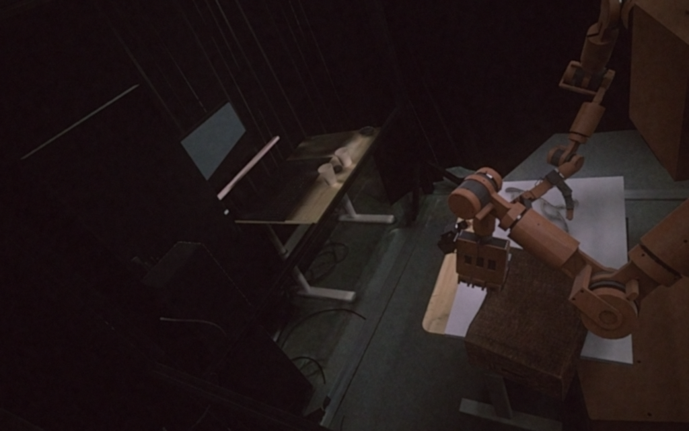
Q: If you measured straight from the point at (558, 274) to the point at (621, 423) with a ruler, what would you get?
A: ~0.54 m.
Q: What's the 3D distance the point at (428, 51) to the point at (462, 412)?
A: ~1.98 m.
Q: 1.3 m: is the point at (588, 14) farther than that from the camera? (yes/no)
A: Yes.
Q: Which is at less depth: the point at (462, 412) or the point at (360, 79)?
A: The point at (462, 412).
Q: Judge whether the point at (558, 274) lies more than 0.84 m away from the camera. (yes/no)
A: Yes.
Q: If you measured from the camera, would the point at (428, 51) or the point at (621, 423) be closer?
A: The point at (621, 423).
